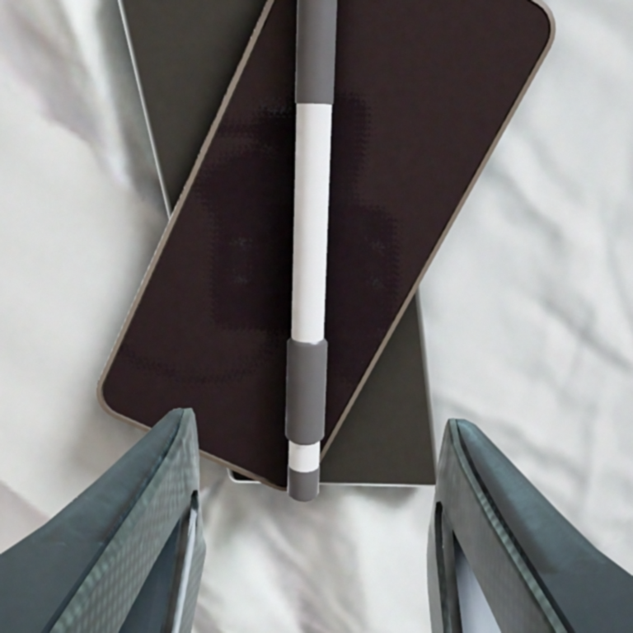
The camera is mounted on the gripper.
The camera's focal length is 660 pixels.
Could you estimate how far the white pen near (313,381) is from the camera?
1. 57 mm 2. 31 mm 3. 188 mm 4. 104 mm
3
Could you estimate how far pixel (114,464) is from the camera?
1. 81 mm 2. 331 mm 3. 163 mm
1
Could you estimate how far pixel (274,96) is from the camera?
1. 93 mm 2. 25 mm 3. 48 mm 4. 178 mm
4
